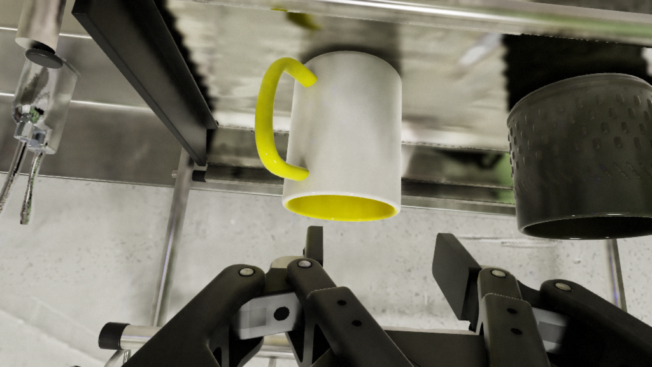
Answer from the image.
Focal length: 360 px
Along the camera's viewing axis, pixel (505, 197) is 15.7in out.
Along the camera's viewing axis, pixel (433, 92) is 11.4in out.
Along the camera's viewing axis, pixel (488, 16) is 7.0in out.
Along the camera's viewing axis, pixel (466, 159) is 15.3in out.
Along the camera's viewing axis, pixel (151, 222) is 16.9in out.
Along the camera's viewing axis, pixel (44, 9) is 6.6in out.
